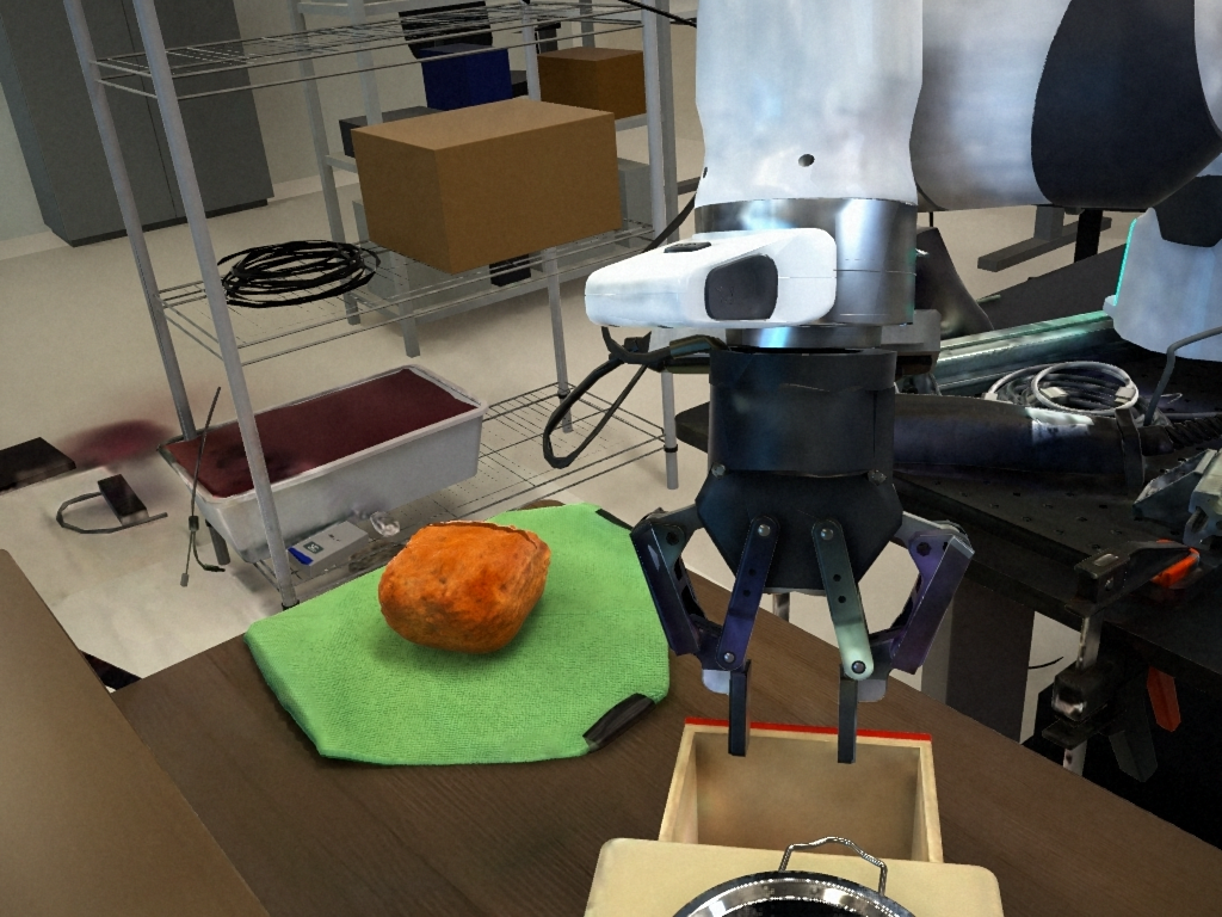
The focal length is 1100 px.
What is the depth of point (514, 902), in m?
0.548
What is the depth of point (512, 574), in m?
0.717
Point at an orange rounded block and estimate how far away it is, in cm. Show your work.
Pixel: (481, 589)
Edge pixels: (383, 571), (540, 598)
Size in the image = √((540 - 383)² + (598 - 571)²) = 159 px
Real size ≈ 10.7 cm
Depth = focal length · real size / size in the image = 1100 · 10.7 / 159 = 74.0 cm
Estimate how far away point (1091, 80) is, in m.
0.395
